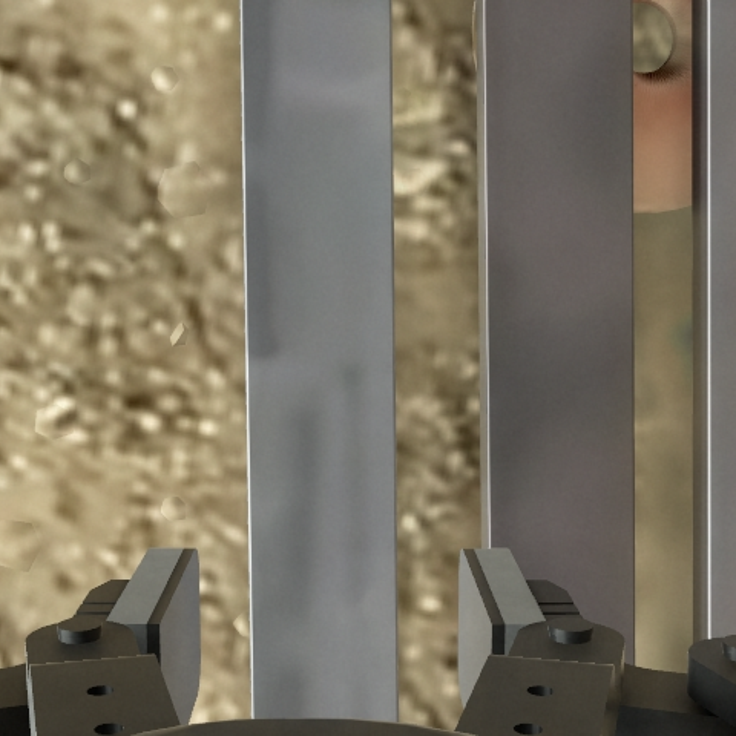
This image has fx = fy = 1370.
Input: To line the hand up with the spot at (529, 101), how far left or right, and how far up or down (inches)? No need to be exact. Just the number. Positive means left and up.
Output: -1, +3
Input: how far left right up down to get on the spot at (546, 69)
Report lengths in inches. No need to be exact. Just the number. Use signs: + is left and up.
Output: -1, +3
Input: How far is it from the fingertips to the spot at (525, 220) (inches)? No need to be exact. Just the number.
Output: 3
